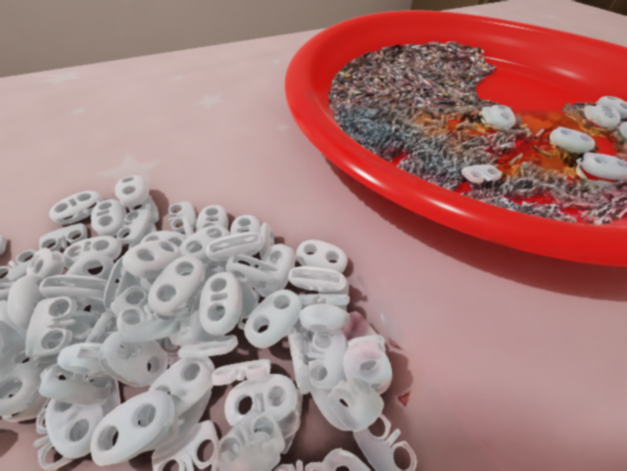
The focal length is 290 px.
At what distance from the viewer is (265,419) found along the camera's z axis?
8.4 cm

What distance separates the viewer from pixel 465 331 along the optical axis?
109 millimetres

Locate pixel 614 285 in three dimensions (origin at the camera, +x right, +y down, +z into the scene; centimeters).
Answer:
(12.7, 2.1, 12.3)

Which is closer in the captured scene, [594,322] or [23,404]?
[23,404]

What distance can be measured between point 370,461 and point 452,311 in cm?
6.0

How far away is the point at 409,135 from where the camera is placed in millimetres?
172

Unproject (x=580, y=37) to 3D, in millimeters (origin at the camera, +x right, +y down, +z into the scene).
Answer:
(211, -156, 231)

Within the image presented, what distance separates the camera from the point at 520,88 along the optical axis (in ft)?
0.740

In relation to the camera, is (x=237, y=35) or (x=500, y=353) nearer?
(x=500, y=353)

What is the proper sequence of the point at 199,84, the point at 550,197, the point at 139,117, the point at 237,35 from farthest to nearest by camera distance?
the point at 237,35
the point at 199,84
the point at 139,117
the point at 550,197

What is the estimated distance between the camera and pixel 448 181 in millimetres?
151

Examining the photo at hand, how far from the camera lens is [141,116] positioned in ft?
0.654

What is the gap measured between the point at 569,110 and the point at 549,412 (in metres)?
0.206

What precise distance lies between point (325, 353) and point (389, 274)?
0.152ft

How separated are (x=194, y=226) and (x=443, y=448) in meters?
0.127

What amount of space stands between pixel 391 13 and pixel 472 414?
29.3cm

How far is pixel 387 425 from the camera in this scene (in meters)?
0.088

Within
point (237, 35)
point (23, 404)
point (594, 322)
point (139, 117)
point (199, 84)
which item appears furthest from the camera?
point (237, 35)

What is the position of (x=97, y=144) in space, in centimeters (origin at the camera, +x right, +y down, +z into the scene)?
(-13.2, -5.5, 17.8)

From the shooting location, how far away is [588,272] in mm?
127

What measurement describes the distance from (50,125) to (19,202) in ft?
0.241

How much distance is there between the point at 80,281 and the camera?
0.102m

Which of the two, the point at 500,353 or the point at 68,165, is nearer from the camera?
the point at 500,353
